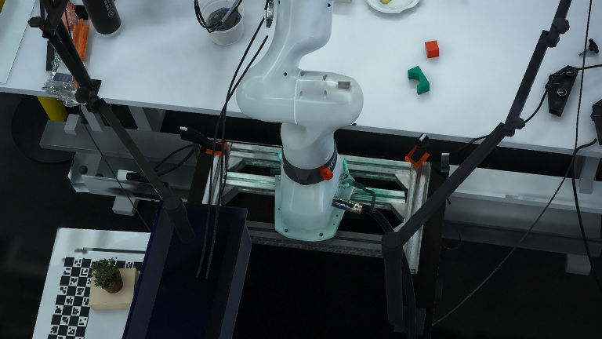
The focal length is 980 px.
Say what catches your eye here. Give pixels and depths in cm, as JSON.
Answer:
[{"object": "plastic tub", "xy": [229, 39], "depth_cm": 249.1}, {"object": "black water bottle", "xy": [110, 20], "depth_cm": 251.3}, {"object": "potted plant", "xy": [113, 282], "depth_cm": 213.0}, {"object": "green arch block", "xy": [424, 82], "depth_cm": 236.0}]

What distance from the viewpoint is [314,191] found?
2.13 meters

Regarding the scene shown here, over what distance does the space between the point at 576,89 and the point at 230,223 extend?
895 millimetres

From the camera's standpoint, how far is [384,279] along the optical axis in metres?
2.17

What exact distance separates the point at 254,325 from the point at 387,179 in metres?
0.46

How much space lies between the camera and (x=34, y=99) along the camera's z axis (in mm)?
3419

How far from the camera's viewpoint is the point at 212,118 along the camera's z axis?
3.34 metres

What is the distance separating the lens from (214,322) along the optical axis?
6.550ft

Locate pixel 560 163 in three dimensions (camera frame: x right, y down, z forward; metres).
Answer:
(0.823, -0.019, 3.123)

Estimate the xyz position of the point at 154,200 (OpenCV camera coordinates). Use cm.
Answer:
(-40.0, 8.4, 267.6)

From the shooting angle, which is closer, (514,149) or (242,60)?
(242,60)

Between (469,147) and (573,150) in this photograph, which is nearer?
(573,150)

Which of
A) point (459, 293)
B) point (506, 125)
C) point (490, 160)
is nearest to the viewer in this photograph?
point (506, 125)

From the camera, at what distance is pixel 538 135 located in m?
2.29

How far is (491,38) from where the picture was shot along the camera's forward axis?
244.3 cm

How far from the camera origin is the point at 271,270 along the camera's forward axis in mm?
2205

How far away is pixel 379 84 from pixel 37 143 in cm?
142.7

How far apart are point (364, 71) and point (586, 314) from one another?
104.6 centimetres
